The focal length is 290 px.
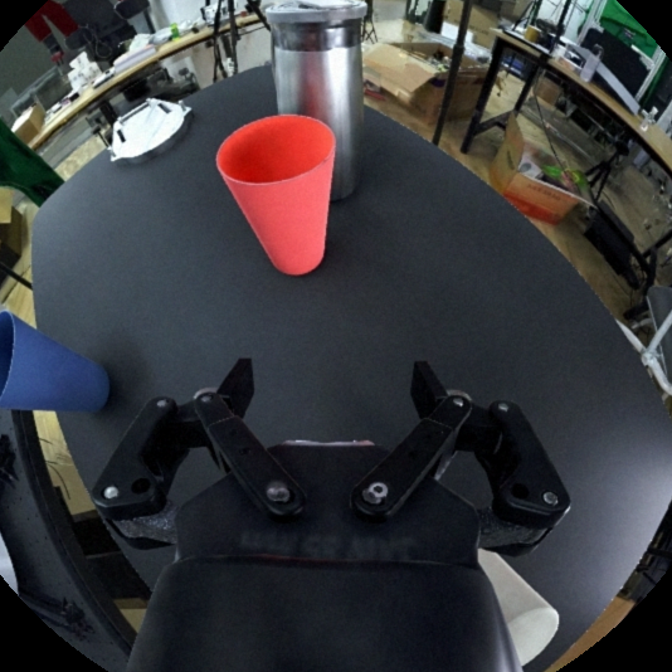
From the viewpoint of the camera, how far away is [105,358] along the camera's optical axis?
10.93 inches

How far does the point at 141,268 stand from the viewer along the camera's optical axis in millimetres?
312

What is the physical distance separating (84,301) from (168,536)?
39.9 centimetres

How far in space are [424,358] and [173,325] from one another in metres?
0.272

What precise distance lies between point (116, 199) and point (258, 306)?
35.3 cm

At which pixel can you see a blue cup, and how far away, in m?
[16, 371], 0.129 m

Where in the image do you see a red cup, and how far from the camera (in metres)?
[292, 194], 0.175 metres

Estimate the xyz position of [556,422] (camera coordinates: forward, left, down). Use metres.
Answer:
(0.256, -0.250, 0.103)

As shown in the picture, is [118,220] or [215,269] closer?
[215,269]

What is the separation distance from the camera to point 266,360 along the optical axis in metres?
0.280

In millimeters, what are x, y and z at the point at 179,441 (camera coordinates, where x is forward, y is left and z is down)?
(104, 64, 45)

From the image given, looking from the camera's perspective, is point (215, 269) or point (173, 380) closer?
point (173, 380)

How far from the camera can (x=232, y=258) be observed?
0.313 metres

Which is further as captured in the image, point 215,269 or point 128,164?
point 128,164

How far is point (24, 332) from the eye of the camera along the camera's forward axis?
144 millimetres

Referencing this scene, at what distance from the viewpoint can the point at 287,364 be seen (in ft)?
0.915

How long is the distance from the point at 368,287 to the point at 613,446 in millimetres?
394

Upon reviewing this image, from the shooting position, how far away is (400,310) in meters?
0.295

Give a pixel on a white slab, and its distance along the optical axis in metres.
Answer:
[141, 137], 0.374 metres

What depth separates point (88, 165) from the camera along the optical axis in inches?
15.51
